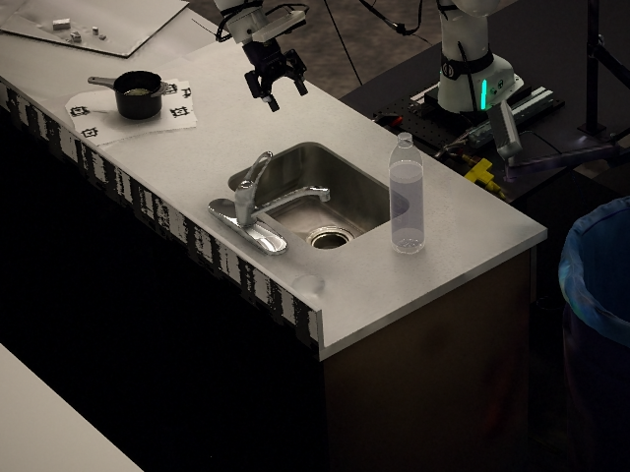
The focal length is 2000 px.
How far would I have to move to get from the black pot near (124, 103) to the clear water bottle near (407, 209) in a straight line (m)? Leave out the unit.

0.88

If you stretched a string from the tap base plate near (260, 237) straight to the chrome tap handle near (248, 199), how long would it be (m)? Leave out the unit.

0.09

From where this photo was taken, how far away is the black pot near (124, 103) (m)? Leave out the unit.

4.76

